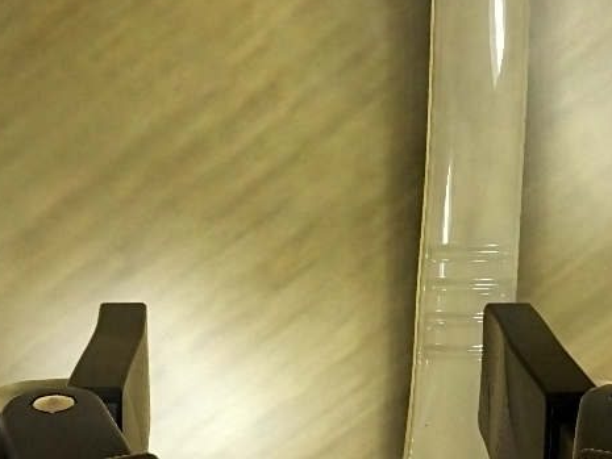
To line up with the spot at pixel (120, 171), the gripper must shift left.
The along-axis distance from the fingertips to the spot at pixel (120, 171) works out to 7.6 centimeters.
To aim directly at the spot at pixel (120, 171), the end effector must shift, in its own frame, up.
